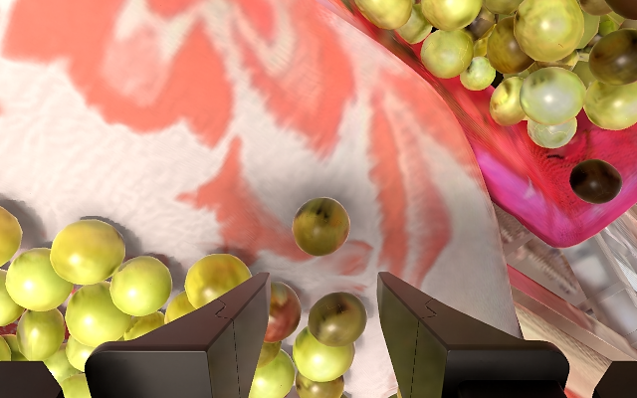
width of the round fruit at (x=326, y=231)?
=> 27 mm
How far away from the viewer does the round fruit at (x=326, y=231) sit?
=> 222 mm
